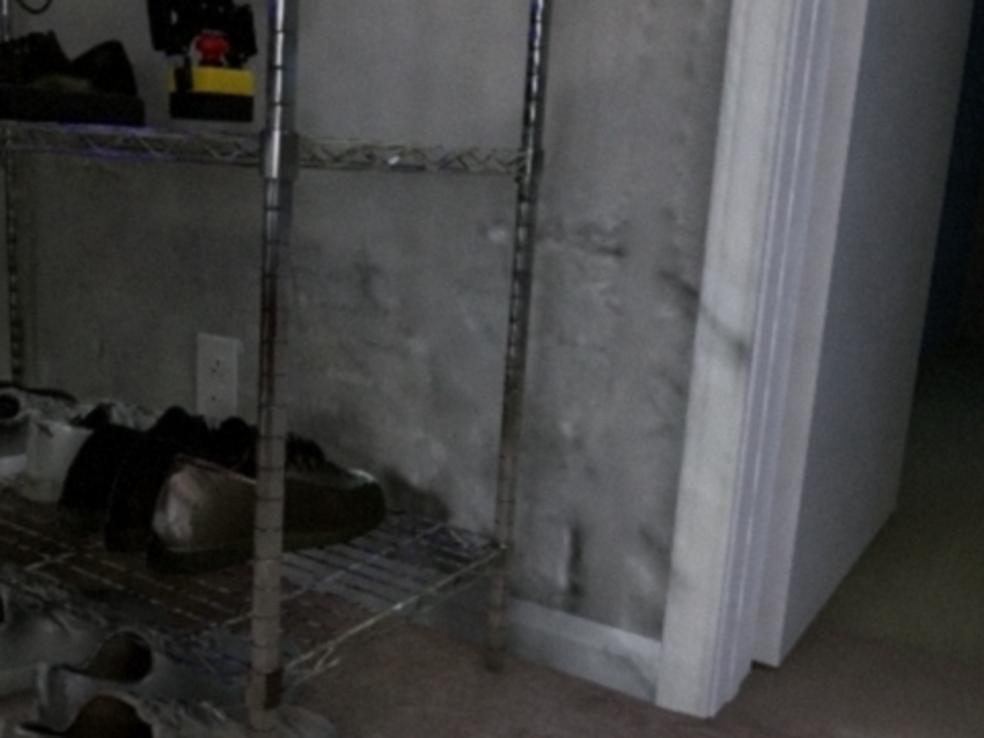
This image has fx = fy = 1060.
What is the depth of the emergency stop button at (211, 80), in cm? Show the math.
Physical size ≈ 9.6 cm
Edges: (211, 37), (211, 120)
Apparent size = 120 - 37 = 83 px
Depth = focal length × physical size / apparent size = 1060 × 9.6 / 83 = 122.6 cm
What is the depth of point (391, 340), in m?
1.302
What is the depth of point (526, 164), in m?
1.084
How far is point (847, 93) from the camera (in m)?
1.104
